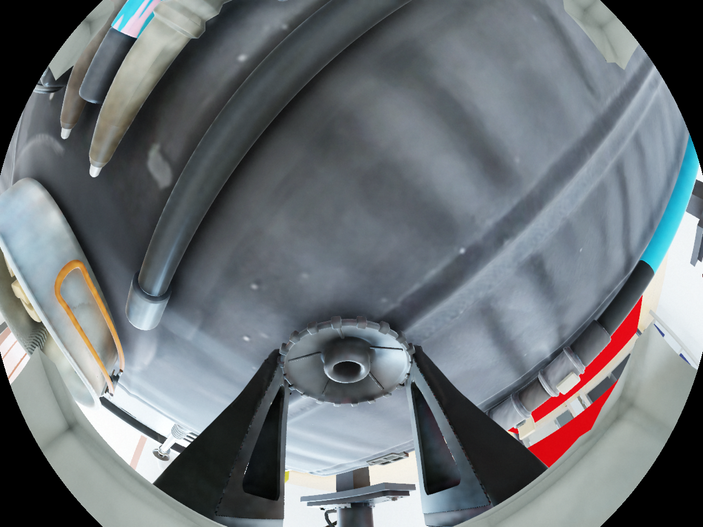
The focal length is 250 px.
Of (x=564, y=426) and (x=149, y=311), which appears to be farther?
(x=564, y=426)

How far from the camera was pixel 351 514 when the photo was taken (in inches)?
10.25

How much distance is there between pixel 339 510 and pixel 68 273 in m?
0.476

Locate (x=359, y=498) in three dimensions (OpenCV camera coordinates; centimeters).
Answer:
(1.3, 37.3, 27.2)

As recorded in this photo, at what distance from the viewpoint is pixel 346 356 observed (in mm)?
86

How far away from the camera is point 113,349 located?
9.2 cm

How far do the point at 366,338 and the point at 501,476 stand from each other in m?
0.067

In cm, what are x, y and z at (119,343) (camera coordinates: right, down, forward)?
(-13.0, 4.5, 9.2)

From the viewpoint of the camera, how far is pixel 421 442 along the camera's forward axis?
0.247ft

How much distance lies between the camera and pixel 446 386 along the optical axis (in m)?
0.069

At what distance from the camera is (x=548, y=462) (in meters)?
0.388

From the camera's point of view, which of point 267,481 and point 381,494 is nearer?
point 267,481

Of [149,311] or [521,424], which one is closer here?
[149,311]

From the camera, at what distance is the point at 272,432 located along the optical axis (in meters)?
0.077

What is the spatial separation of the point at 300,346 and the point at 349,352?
0.018 m

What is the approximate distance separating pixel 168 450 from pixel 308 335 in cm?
70.1

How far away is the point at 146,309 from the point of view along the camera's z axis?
71 mm
